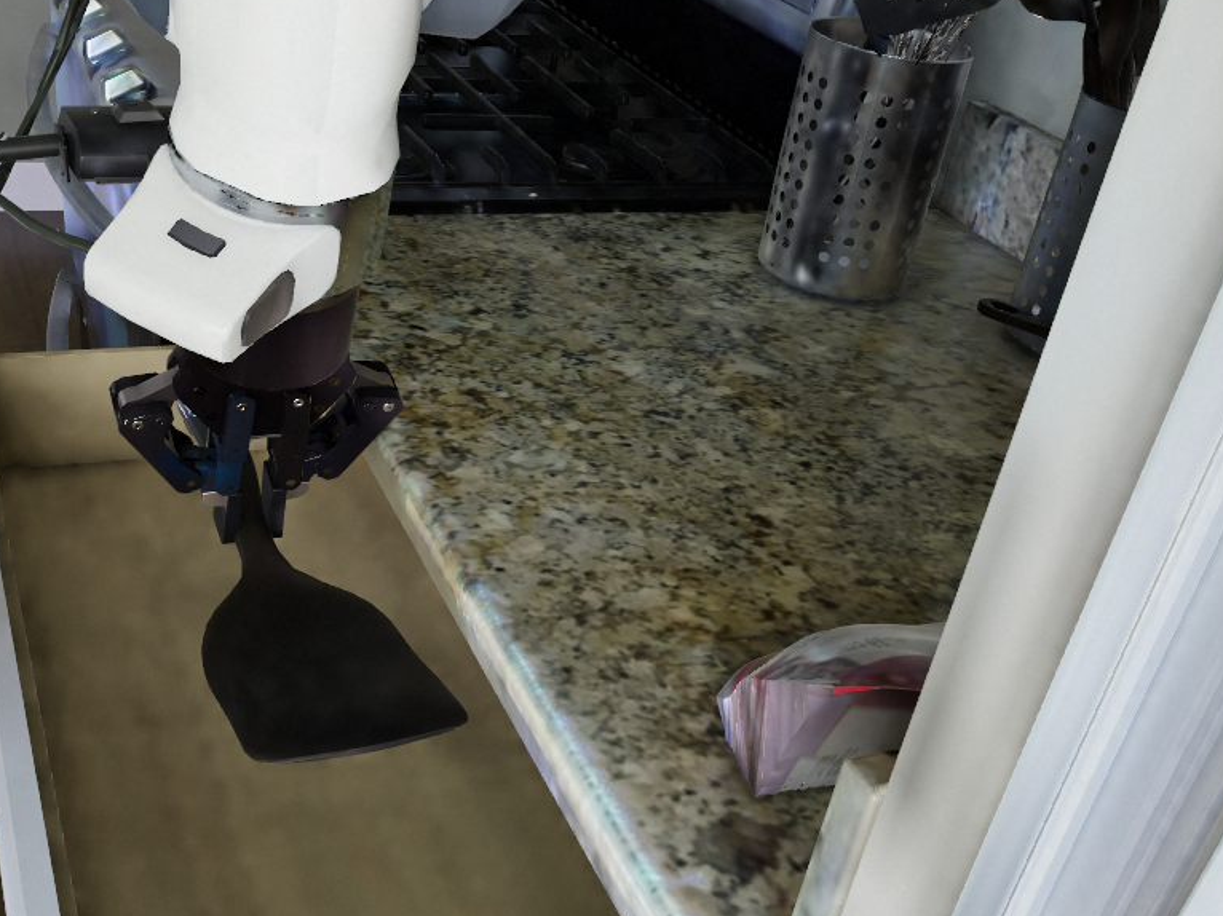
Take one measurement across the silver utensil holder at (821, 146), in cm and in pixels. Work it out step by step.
Physical size ≈ 17.7 cm
Edges: (832, 296), (888, 54)
Size in pixels = √((888 − 832)² + (296 − 54)²) = 248 px
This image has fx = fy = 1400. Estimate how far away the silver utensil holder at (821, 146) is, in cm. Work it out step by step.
Depth = focal length × physical size / size in pixels = 1400 × 17.7 / 248 = 99.9 cm
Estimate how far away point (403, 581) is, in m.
0.98
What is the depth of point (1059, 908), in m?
0.37
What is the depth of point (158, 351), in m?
1.02
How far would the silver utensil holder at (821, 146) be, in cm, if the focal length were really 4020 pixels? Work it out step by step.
Depth = focal length × physical size / size in pixels = 4020 × 17.7 / 248 = 286.9 cm
